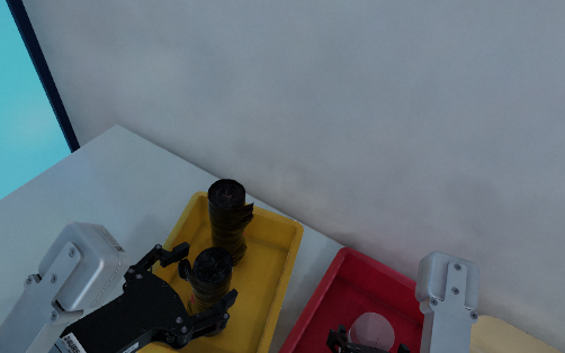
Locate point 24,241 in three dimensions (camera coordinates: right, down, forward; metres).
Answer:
(-0.402, 0.103, 0.530)

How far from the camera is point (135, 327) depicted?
28.9 centimetres

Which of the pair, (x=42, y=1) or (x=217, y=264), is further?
(x=42, y=1)

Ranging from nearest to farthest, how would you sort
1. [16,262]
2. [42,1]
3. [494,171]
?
[494,171]
[16,262]
[42,1]

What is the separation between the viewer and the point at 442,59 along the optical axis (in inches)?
14.36

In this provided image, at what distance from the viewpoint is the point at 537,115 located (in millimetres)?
352

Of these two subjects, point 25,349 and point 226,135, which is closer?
point 25,349

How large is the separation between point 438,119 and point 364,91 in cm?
8.8

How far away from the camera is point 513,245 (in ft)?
1.467

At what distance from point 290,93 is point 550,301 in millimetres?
441

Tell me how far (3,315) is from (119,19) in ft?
1.498

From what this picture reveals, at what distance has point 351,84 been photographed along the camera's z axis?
1.408ft

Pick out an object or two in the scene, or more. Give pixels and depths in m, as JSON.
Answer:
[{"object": "black roll", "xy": [222, 220], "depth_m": 0.441}]

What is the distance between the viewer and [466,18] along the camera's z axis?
33.6 cm

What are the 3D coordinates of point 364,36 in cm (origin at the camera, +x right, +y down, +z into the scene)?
(8.5, -14.6, 39.0)

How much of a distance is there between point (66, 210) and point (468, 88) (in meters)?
0.605

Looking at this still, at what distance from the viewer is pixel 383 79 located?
406 millimetres

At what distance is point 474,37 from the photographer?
1.120ft
